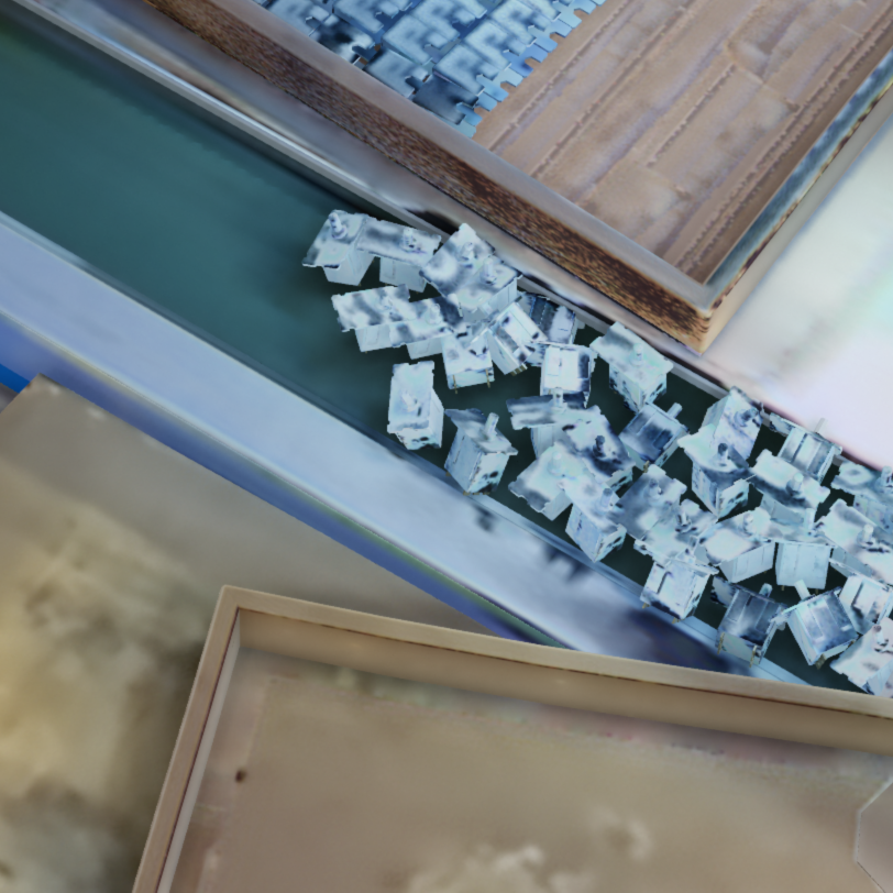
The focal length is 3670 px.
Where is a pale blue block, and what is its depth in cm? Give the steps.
Pixel: (411, 333)
Opposite edges: (389, 337), (462, 318)
Apparent span = √((462 - 389)² + (337 - 318)²) = 75 px
Real span ≈ 4.2 cm
Distance = focal length · real span / apparent span = 3670 · 4.2 / 75 = 205.5 cm
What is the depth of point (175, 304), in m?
2.020
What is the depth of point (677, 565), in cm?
190.3
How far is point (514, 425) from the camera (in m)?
1.949
